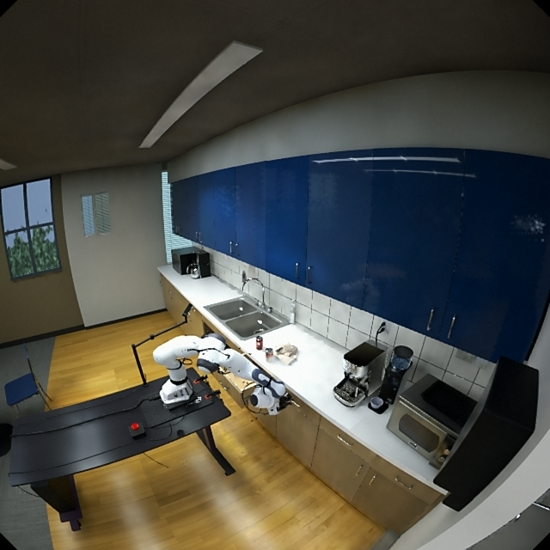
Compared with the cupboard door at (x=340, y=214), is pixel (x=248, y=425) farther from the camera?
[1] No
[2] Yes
2

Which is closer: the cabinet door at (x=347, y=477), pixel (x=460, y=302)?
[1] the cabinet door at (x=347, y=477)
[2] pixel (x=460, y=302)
2

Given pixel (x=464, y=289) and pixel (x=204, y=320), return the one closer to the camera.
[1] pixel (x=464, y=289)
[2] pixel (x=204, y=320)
1

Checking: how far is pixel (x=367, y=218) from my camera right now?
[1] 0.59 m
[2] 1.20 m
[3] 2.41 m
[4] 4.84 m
2

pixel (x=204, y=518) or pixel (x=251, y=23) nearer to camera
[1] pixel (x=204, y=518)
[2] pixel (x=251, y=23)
2

